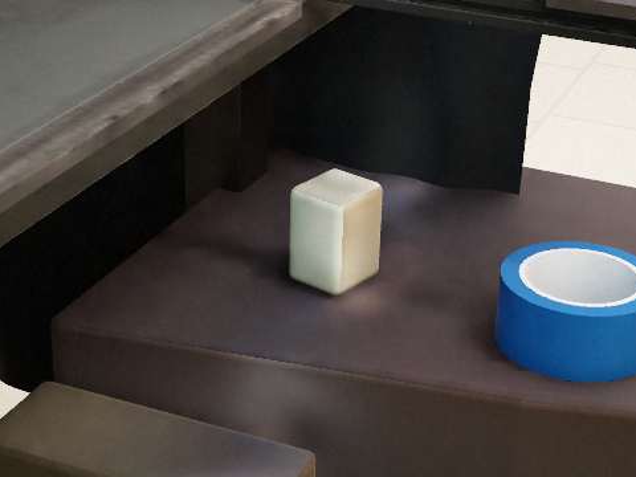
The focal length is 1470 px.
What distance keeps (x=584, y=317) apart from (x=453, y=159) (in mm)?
292

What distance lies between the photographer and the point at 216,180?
113.5cm

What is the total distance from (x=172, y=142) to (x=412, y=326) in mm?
376

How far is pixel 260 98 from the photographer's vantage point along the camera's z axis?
1128mm

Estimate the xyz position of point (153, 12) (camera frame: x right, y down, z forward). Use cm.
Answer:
(-9.8, -13.5, 87.7)

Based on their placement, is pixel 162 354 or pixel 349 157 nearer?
pixel 162 354

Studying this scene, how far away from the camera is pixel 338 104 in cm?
116.4

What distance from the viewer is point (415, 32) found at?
110.7 cm

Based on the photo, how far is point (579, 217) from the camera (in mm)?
1108

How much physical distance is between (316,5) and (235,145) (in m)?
0.211

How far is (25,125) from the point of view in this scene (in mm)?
710

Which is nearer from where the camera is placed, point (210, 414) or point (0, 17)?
point (0, 17)

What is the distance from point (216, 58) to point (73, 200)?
1.794ft

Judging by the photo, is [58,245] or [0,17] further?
[58,245]

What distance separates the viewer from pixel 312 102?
46.34 inches

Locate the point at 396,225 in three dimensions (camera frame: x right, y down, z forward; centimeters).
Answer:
(5.8, -0.9, 108.6)

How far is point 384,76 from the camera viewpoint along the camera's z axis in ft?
3.717
